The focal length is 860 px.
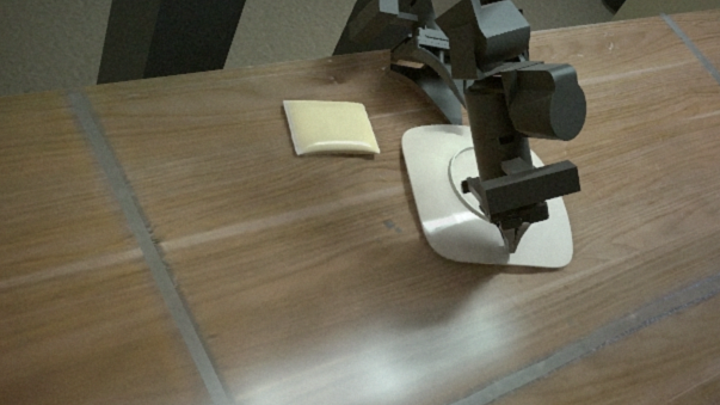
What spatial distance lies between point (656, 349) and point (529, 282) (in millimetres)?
169

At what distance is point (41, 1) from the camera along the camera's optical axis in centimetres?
220.4

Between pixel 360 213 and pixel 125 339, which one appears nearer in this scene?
pixel 125 339

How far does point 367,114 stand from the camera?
3.496 ft

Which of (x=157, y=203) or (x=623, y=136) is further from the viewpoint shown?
(x=623, y=136)

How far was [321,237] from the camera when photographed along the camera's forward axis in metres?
0.920

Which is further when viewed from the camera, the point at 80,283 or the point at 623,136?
the point at 623,136

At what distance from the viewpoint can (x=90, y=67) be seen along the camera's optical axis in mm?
2127

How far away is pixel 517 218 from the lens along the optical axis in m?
0.866

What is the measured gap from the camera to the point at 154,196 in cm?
87.4

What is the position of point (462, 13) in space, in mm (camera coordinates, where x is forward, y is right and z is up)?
(834, 100, 184)

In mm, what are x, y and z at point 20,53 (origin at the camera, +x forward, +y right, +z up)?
(2076, -823, 362)

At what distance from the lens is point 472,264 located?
97.4cm

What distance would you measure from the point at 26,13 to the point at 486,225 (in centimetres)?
161.3

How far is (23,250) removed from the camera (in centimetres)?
78.4

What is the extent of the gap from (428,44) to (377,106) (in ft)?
0.338

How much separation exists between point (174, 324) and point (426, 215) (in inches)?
12.80
